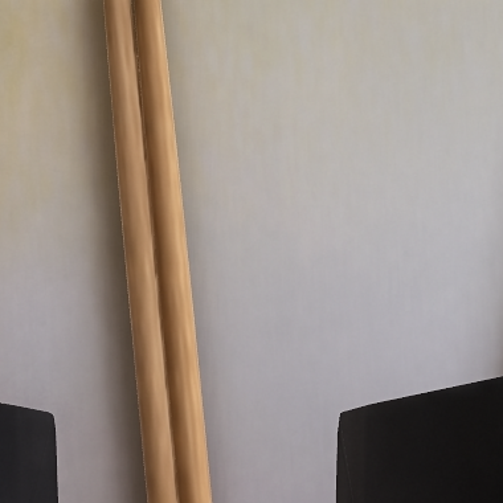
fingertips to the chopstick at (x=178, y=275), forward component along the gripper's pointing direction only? 9.1 cm
